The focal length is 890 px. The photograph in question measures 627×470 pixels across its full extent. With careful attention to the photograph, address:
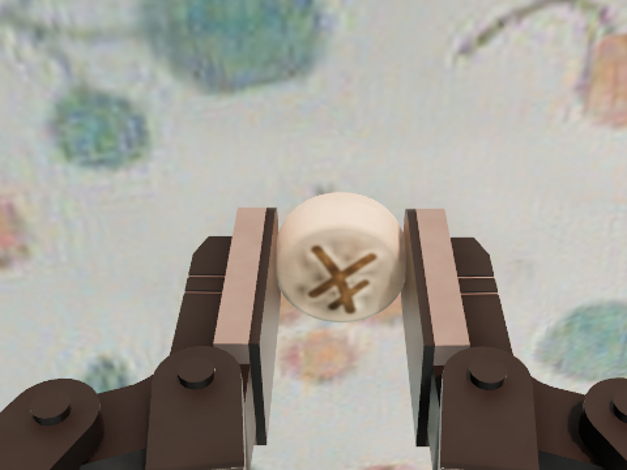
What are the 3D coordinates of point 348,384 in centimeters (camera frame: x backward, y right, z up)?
(-23.8, 0.9, -4.0)

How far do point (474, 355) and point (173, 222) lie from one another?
0.101 m

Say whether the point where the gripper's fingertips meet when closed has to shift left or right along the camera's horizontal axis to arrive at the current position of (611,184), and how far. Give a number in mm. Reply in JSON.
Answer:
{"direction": "right", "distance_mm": 61}

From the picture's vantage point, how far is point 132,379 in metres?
0.239

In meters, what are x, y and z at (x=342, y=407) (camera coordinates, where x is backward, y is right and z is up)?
(-0.244, 0.008, -0.047)

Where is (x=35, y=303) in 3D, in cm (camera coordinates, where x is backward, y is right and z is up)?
(-22.3, -6.9, -1.7)

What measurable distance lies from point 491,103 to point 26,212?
0.352 feet

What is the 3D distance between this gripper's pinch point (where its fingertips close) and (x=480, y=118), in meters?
0.053

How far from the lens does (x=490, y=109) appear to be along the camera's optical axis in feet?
0.609

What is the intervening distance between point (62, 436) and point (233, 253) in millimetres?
43

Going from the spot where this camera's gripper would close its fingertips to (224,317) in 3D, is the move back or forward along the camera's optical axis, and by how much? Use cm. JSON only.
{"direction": "back", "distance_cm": 2.6}

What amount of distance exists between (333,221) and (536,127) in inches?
2.40

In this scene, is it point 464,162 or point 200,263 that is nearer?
point 200,263

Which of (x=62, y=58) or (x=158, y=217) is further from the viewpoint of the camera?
(x=158, y=217)

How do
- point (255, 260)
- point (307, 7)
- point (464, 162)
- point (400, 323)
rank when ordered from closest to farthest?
point (255, 260) → point (307, 7) → point (464, 162) → point (400, 323)

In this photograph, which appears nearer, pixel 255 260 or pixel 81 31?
pixel 255 260

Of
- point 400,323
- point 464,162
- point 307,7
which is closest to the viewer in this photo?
point 307,7

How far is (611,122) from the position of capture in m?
0.187

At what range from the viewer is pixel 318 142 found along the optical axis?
7.57 inches

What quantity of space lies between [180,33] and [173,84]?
0.012 metres

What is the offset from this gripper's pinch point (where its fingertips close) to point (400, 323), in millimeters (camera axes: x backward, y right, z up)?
(-66, 17, -16)

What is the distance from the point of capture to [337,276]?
0.157 metres

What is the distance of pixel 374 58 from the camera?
0.589ft

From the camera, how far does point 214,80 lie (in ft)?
0.603

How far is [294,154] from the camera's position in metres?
0.194

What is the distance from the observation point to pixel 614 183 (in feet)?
0.642

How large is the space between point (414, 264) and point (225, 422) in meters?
0.043
